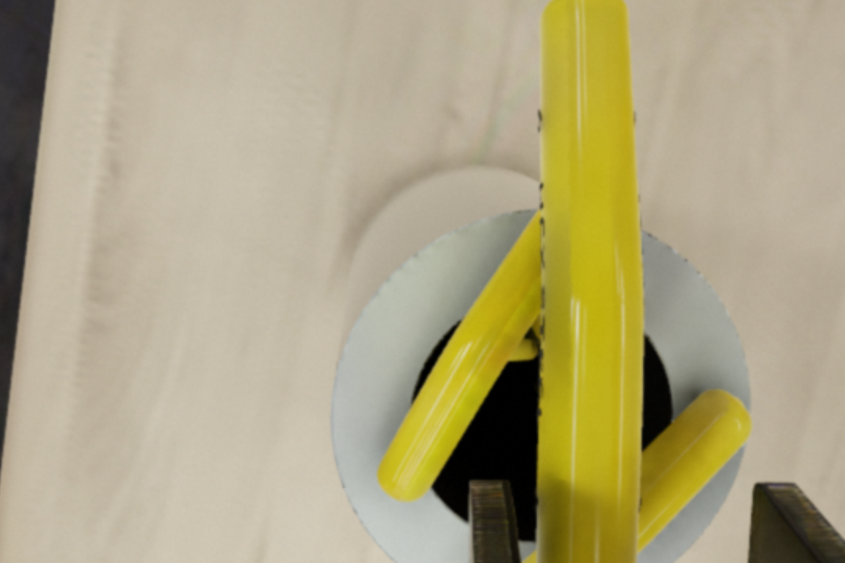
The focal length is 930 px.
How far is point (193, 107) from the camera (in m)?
0.35
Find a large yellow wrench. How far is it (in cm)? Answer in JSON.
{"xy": [609, 274], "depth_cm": 16.6}
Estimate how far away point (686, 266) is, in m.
0.21
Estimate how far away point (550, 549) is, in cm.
16.9
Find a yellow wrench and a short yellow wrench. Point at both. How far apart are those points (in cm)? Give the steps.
Yellow wrench: pixel (440, 405), depth ≈ 19.9 cm
Short yellow wrench: pixel (679, 477), depth ≈ 20.3 cm
Gap in the image plane ≈ 5.5 cm
Depth gap = 20.3 - 19.9 = 0.4 cm
Total distance = √(gap in the image plane² + depth gap²) = √(5.5² + 0.4²) = 5.5 cm
